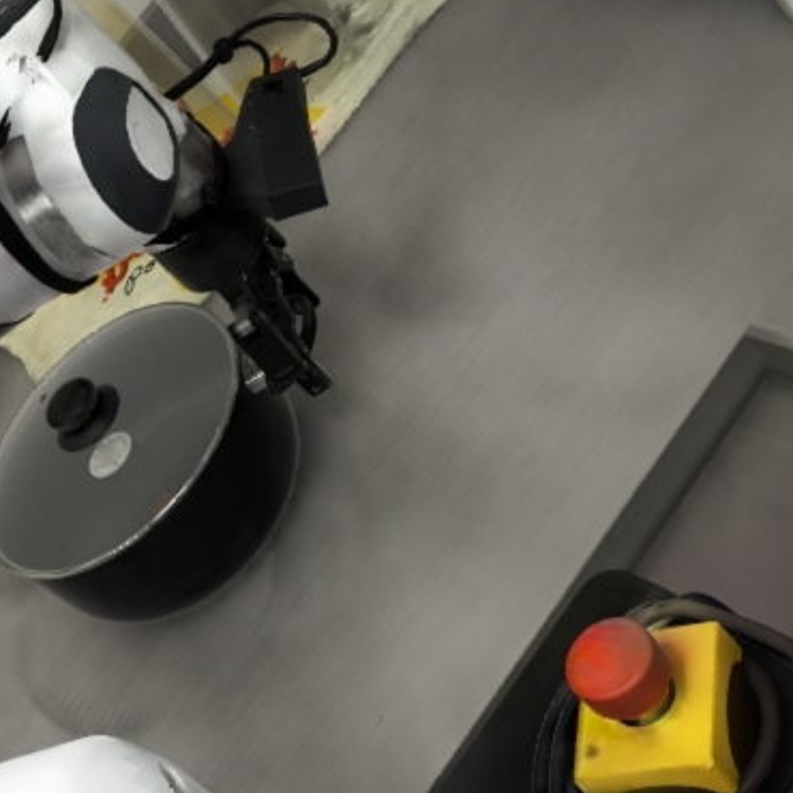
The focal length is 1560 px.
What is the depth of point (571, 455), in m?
1.046
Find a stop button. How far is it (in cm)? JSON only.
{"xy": [665, 714], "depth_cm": 72.3}
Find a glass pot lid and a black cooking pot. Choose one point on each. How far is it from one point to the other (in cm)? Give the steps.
Glass pot lid: pixel (116, 404), depth ≈ 114.9 cm
Black cooking pot: pixel (245, 515), depth ≈ 112.8 cm
Gap in the image plane ≈ 12.6 cm
Depth gap = 114.9 - 112.8 = 2.1 cm
Straight-line distance = √(gap in the image plane² + depth gap²) = √(12.6² + 2.1²) = 12.8 cm
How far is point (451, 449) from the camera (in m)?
1.115
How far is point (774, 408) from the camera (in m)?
1.101
